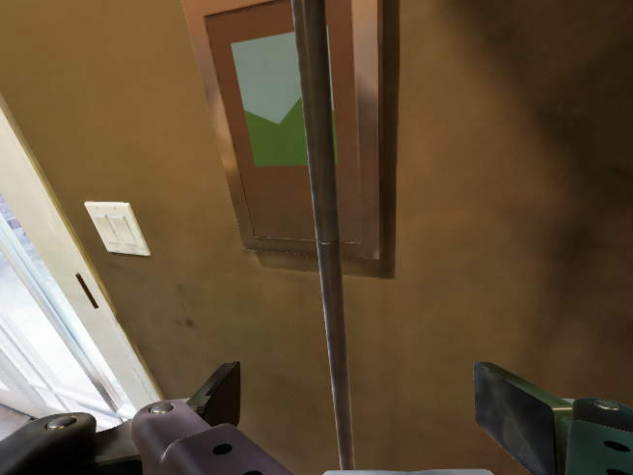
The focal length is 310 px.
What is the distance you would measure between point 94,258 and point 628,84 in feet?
2.90

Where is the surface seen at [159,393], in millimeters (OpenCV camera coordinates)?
(-463, 458, 906)

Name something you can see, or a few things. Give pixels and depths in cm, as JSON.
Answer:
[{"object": "floor lamp", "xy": [330, 249], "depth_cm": 22.3}]

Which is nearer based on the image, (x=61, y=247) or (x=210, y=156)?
(x=210, y=156)

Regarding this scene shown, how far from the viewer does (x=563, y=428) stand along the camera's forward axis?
7.7 centimetres

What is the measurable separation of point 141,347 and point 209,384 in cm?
87.9

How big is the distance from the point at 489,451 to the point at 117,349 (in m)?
0.93

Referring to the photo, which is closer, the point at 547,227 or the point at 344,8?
the point at 344,8

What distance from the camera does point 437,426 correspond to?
59.9 cm

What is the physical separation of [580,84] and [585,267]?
0.679ft

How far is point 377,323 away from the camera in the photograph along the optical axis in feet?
1.70

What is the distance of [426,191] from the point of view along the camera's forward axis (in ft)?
1.26

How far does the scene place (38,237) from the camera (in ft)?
2.33

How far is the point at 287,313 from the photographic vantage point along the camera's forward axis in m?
0.57

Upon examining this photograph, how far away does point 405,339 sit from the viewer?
51.5cm

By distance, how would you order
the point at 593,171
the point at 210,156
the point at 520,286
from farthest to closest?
the point at 210,156
the point at 520,286
the point at 593,171

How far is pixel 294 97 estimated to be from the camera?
358 millimetres

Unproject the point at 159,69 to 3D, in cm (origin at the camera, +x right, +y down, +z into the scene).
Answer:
(-21.1, -22.5, 41.2)
